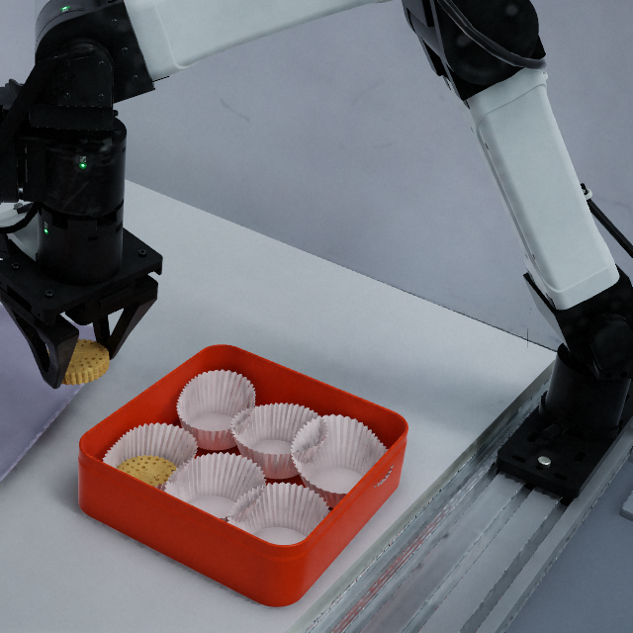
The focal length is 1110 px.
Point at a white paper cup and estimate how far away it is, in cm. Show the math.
Pixel: (172, 439)
Edge pixels: (120, 439), (191, 459)
Span in the image = sqrt((191 - 120)**2 + (459 - 439)**2) = 74 px
True span ~ 5.5 cm
Distance = focal length * true span / span in the image = 1110 * 5.5 / 74 = 82.5 cm
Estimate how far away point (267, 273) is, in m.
1.151
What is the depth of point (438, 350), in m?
1.054
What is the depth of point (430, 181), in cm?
113.8
